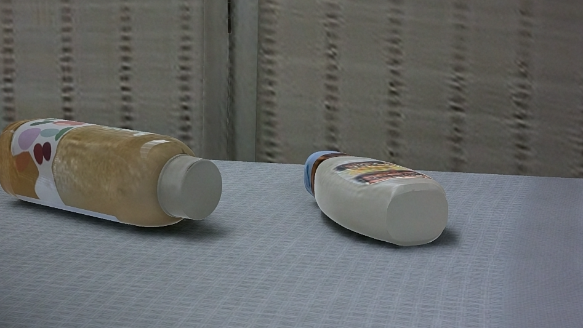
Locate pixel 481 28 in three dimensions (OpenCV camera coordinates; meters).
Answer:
(0.195, -0.139, 1.131)

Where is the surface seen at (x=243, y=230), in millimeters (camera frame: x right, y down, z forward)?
(-32, 44, 735)

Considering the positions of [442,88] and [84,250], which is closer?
[84,250]

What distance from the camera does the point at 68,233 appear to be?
28.35 inches

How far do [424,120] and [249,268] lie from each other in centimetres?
53.9

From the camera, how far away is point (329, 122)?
1.143 m

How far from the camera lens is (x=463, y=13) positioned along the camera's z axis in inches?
44.39

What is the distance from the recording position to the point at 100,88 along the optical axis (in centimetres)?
114.9

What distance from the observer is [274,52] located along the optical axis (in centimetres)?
112.7

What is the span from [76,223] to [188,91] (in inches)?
16.11

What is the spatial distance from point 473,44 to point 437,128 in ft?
0.310

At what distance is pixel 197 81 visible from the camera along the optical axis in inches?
44.67

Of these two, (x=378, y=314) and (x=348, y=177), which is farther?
(x=348, y=177)

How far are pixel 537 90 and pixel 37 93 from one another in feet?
1.715

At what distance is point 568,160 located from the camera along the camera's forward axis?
1.161 meters

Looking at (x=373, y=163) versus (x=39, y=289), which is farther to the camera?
(x=373, y=163)

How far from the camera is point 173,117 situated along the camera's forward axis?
45.07 inches
